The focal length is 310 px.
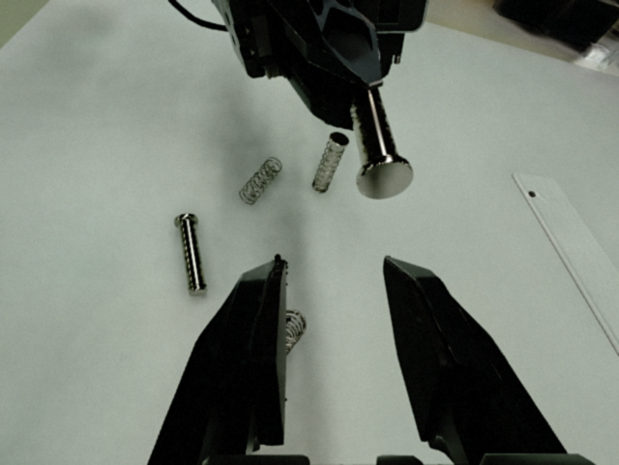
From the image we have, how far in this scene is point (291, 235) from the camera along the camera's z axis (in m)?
0.253

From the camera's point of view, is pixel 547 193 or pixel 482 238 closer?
pixel 482 238

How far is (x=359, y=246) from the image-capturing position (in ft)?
0.867

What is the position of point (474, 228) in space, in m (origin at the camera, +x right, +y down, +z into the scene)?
(0.169, -0.004, 0.315)

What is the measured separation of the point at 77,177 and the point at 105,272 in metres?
0.088

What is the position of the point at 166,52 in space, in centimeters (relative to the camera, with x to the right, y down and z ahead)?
(-16.4, -20.7, 35.4)

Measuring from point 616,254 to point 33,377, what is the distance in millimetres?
532

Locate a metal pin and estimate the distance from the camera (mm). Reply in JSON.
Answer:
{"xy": [394, 170], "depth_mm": 89}

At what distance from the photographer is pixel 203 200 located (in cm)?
25.1

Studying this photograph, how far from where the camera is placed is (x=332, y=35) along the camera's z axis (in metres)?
0.119

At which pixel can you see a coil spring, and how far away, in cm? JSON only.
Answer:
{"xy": [290, 342], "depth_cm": 16.0}

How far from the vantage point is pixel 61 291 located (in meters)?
0.188

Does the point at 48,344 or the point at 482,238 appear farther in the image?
the point at 482,238

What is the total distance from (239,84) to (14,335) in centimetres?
30.3

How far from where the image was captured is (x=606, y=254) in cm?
34.5

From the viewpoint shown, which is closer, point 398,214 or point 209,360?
point 209,360

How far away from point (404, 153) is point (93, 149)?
0.308 meters

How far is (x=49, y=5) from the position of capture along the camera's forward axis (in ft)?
1.148

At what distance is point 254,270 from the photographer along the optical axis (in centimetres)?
8.9
